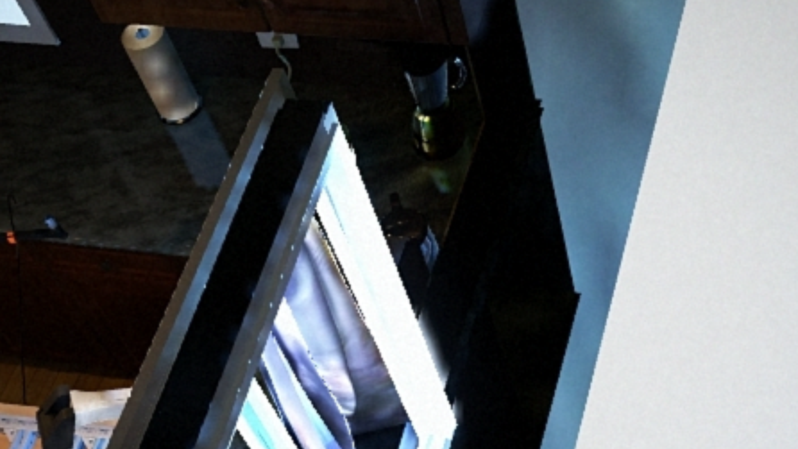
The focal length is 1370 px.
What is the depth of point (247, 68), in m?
3.90
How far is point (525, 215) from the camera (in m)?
4.19
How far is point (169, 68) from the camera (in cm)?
373.1
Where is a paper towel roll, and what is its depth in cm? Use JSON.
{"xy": [179, 92], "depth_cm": 380.3}
